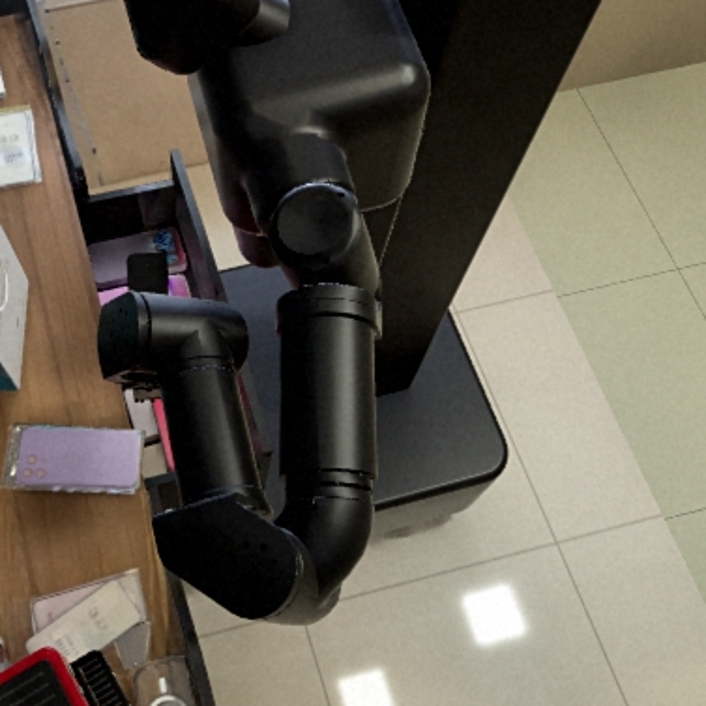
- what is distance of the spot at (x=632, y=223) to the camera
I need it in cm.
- 240.0 centimetres.
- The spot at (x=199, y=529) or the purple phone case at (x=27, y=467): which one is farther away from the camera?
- The purple phone case at (x=27, y=467).
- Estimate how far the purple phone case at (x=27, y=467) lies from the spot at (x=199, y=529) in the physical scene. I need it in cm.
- 52.4 centimetres.
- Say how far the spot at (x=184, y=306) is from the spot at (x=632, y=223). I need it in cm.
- 183.0 centimetres.
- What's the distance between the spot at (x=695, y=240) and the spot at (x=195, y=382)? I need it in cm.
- 192.7 centimetres.
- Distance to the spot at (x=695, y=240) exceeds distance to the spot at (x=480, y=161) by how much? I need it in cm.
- 131.1 centimetres.
